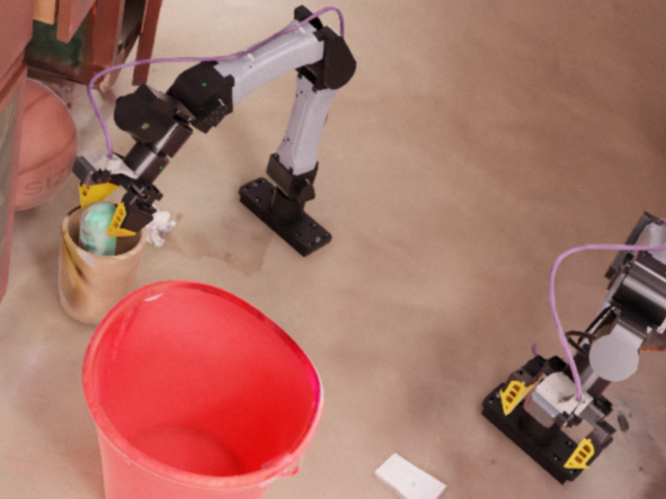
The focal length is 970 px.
[request] Distance from camera to the surface at <299, 212>: does it exceed 2.7 metres? Answer in JSON.
[reply] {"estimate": false}
[request] Distance from camera to the surface at <142, 213>: does it exceed 3 metres? Answer in JSON.
[reply] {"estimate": false}
[request] Distance from camera to the white card near <410, 490>: does it exceed 1 metre? Answer in JSON.
[reply] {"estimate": true}
[request] Distance from camera to the red plastic bucket near <241, 384>: does it exceed 2.8 metres? Answer in JSON.
[reply] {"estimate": false}
